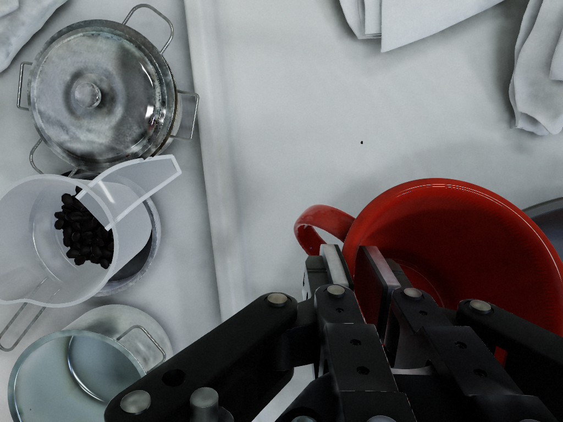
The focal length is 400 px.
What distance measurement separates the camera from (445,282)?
9.04 inches

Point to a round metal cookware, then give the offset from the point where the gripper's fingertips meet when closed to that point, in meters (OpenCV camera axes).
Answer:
[98, 23], offset (-0.148, -0.148, 0.099)

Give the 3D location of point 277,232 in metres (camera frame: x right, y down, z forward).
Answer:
(-0.003, 0.017, 0.318)

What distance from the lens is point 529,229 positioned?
165 mm

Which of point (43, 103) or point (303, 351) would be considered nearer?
point (303, 351)

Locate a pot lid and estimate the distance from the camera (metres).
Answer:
(105, 94), 0.264 metres

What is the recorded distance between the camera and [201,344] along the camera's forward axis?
9.8 cm

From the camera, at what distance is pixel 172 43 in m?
0.309

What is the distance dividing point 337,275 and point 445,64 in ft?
0.762

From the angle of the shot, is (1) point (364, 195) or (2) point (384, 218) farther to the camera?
(1) point (364, 195)

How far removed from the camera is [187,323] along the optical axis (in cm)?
33.5

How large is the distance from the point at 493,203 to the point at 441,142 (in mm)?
150

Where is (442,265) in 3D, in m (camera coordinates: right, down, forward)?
(0.090, 0.030, 0.225)

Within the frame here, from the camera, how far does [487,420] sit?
0.071 metres

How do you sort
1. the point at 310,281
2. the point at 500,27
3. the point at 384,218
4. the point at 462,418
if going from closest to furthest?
the point at 462,418 < the point at 310,281 < the point at 384,218 < the point at 500,27

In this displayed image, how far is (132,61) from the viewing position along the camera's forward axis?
10.34 inches

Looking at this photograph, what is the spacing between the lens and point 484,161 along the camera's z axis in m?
0.307

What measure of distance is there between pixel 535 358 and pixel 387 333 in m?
0.040

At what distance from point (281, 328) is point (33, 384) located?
27.8cm
